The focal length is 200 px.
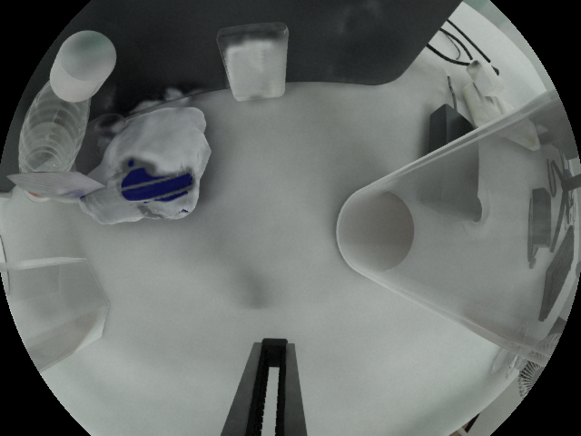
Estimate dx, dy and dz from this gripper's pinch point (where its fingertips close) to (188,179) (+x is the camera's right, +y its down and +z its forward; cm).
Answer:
(-5.5, -10.2, 2.3)

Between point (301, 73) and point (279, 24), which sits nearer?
point (279, 24)

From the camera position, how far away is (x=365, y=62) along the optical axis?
0.379ft

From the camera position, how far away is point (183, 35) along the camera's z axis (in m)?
0.074

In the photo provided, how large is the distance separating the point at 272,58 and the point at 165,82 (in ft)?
0.273

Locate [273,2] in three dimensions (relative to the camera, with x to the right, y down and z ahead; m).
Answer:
(-0.009, -0.114, 0.064)

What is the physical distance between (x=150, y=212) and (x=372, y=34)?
186 mm

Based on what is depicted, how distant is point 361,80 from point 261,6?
105mm

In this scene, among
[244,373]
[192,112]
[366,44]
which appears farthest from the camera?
[192,112]

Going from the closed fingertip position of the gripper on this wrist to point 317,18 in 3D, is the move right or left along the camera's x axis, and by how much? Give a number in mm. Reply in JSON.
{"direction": "right", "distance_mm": 24}

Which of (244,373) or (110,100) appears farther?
(110,100)

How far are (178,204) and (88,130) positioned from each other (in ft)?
0.351

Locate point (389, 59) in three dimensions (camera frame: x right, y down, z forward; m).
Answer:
(0.076, -0.120, 0.109)

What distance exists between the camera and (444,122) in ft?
0.425

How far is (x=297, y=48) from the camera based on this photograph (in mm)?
103

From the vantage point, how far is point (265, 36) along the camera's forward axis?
0.081 meters

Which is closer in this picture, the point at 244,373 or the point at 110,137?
the point at 244,373

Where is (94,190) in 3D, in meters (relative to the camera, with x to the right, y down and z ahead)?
(-0.137, -0.019, 0.095)

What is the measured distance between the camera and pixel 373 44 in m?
0.096

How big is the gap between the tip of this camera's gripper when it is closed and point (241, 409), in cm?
4.4

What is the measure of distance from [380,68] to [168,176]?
0.567 feet

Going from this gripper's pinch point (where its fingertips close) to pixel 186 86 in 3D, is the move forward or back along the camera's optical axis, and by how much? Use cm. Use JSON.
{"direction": "forward", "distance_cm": 3.0}

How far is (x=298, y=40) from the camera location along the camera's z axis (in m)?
0.095

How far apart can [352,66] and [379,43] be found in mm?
32

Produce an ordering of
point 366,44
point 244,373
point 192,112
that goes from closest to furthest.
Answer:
point 244,373 → point 366,44 → point 192,112

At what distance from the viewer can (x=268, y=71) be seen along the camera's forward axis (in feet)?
0.369

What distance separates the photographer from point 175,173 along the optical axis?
0.342ft
